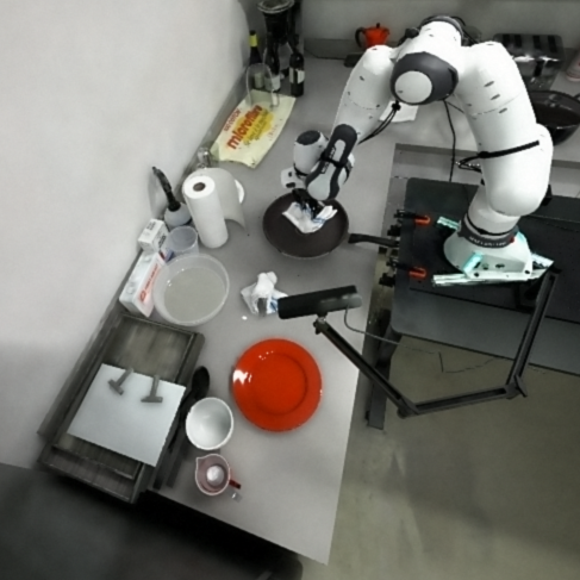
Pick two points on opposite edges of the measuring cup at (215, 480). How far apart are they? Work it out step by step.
Real span ≈ 8.2 cm
Opposite edges: (199, 488), (229, 474)
Span in the image = √((229 − 199)² + (488 − 474)²) = 33 px
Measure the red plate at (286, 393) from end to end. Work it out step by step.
Real span ≈ 25.8 cm
Opposite edges: (276, 338), (276, 430)
Span in the image = 430 − 338 = 92 px
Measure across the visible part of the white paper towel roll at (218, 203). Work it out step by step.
Real span ≈ 19.0 cm
Opposite edges: (190, 215), (238, 196)
Span in the image = √((238 − 190)² + (215 − 196)²) = 52 px
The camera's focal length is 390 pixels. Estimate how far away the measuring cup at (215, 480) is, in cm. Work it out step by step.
Depth = focal length × real span / span in the image = 390 × 8.2 / 33 = 96.9 cm
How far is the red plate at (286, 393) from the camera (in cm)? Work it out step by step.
Depth = focal length × real span / span in the image = 390 × 25.8 / 92 = 109.4 cm
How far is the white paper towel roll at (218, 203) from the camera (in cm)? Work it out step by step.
Depth = focal length × real span / span in the image = 390 × 19.0 / 52 = 142.5 cm
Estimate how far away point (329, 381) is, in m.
1.152
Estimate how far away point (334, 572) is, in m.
1.594
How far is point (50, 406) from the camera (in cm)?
111.5
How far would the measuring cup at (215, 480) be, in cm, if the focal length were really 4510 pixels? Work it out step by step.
Depth = focal length × real span / span in the image = 4510 × 8.2 / 33 = 1120.7 cm
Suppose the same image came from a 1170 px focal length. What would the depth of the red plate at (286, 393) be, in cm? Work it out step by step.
Depth = focal length × real span / span in the image = 1170 × 25.8 / 92 = 328.1 cm
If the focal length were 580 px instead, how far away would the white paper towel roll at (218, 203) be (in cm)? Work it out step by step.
Depth = focal length × real span / span in the image = 580 × 19.0 / 52 = 211.9 cm
